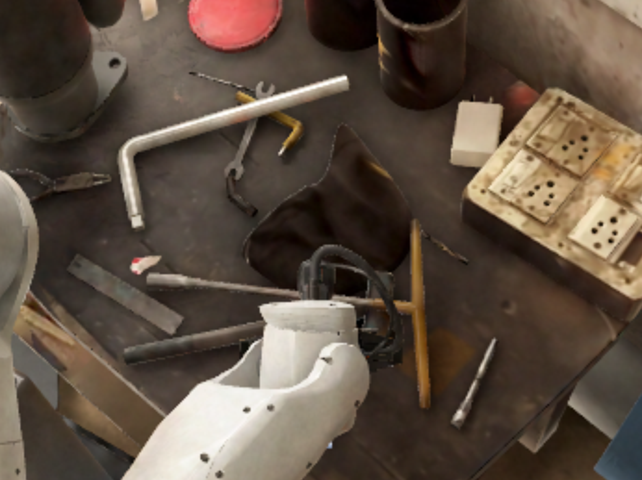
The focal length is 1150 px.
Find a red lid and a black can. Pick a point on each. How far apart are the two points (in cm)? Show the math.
Red lid: at (225, 6), depth: about 134.4 cm
Black can: at (433, 45), depth: about 115.8 cm
Offset across the image: about 22.4 cm
Depth offset = 134.4 - 115.8 = 18.6 cm
Straight-line distance = sqrt(offset across the image^2 + depth offset^2) = sqrt(22.4^2 + 18.6^2) = 29.1 cm
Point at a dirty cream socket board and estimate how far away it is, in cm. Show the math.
Pixel: (589, 236)
Opposite edges: (544, 272), (631, 130)
Apparent span = sqrt((631 - 544)^2 + (272 - 130)^2) = 167 px
True span: about 16.6 cm
Depth = focal length * true span / apparent span = 1150 * 16.6 / 167 = 114.3 cm
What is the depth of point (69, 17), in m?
1.142
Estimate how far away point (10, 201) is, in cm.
78.5
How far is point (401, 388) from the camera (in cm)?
115.4
